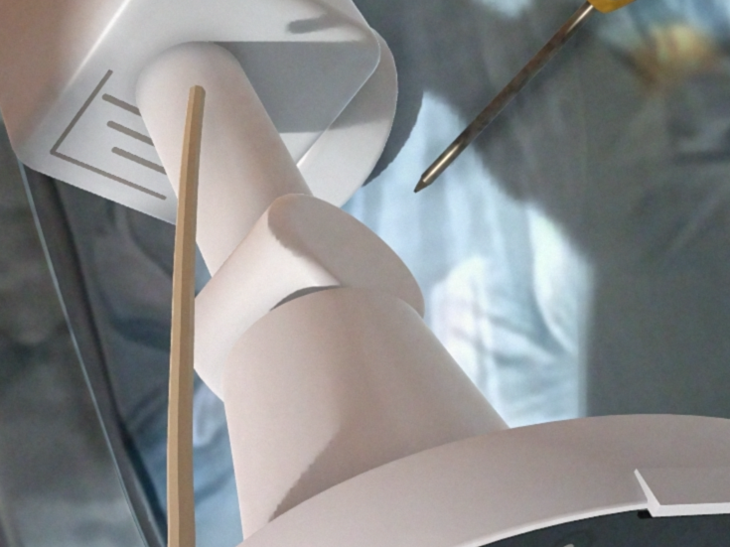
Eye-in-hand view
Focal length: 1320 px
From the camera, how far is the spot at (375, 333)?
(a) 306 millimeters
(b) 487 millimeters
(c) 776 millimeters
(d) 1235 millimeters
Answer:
a
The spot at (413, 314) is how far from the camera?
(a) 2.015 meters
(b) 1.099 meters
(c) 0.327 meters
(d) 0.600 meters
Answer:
c
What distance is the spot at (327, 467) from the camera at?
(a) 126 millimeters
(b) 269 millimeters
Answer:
b
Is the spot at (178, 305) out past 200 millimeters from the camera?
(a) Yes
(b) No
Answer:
a
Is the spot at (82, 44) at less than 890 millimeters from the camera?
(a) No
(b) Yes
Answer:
b
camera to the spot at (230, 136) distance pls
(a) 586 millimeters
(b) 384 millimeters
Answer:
b
